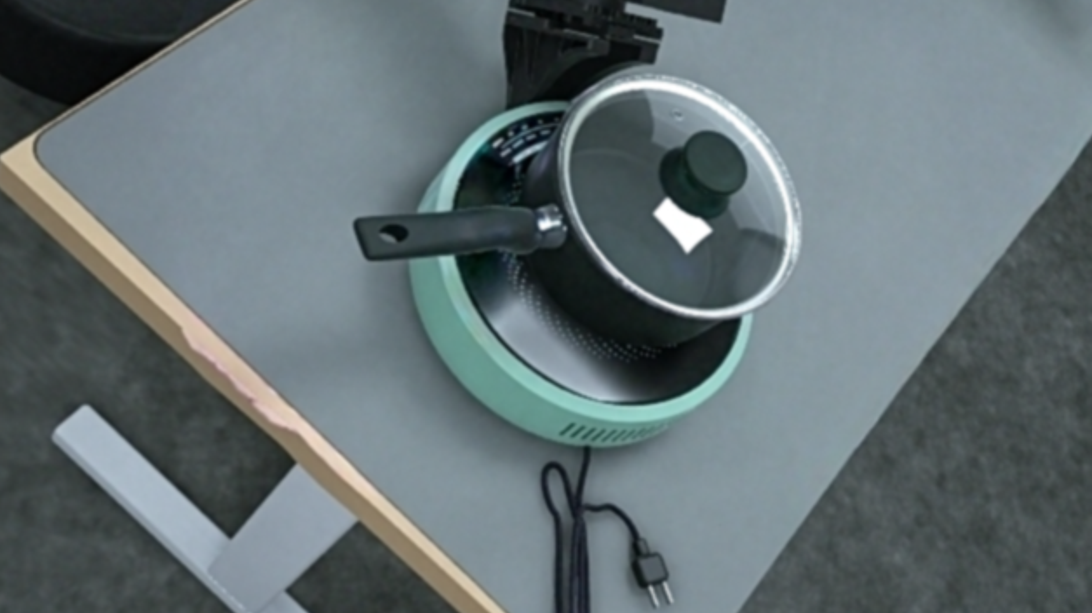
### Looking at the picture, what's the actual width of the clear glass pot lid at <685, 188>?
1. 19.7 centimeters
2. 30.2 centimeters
1. 19.7 centimeters

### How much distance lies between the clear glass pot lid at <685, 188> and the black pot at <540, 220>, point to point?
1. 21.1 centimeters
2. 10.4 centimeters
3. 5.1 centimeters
2. 10.4 centimeters

